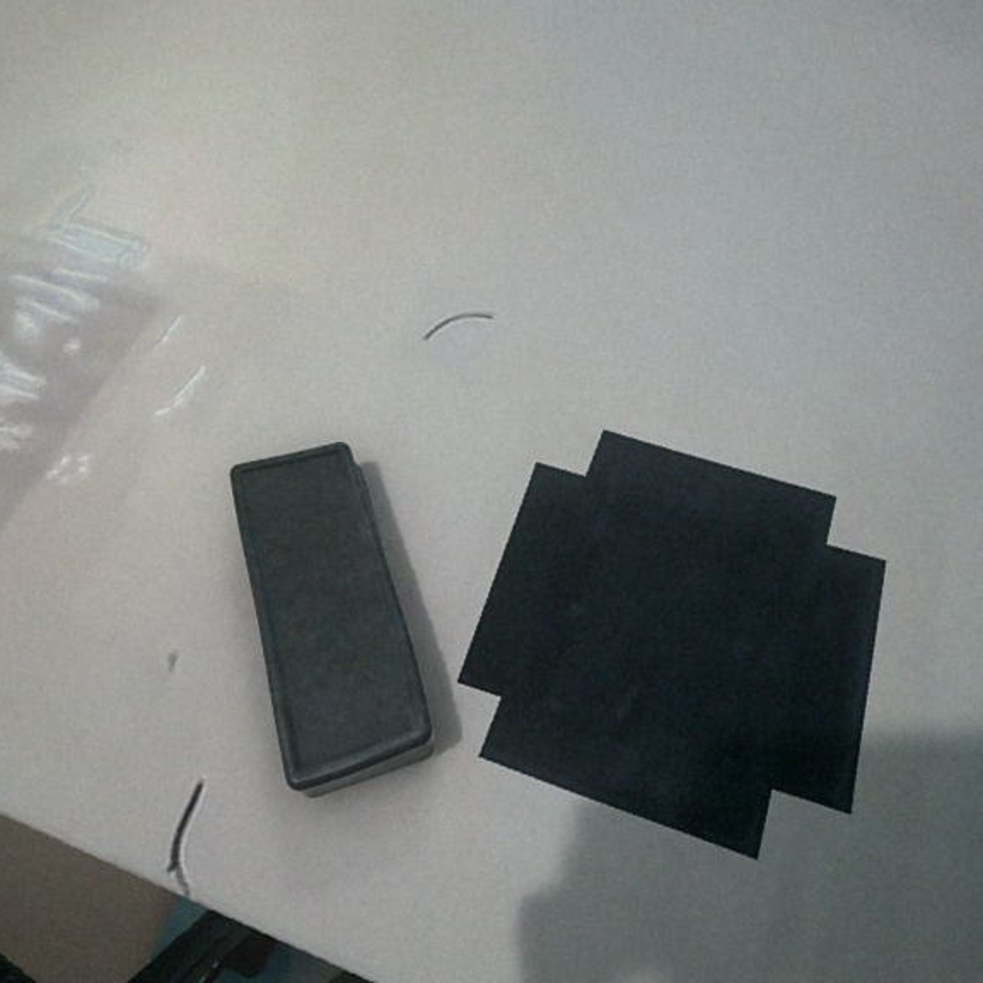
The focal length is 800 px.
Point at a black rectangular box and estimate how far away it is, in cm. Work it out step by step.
Position in the image: (348, 666)
Opposite edges: (293, 452), (365, 781)
Apparent size = sqrt((365 - 293)**2 + (781 - 452)**2) = 337 px
Real size ~ 12.9 cm
Distance = focal length * real size / apparent size = 800 * 12.9 / 337 = 30.6 cm
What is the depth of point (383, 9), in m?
0.51
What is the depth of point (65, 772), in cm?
29.0
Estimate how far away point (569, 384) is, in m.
0.37
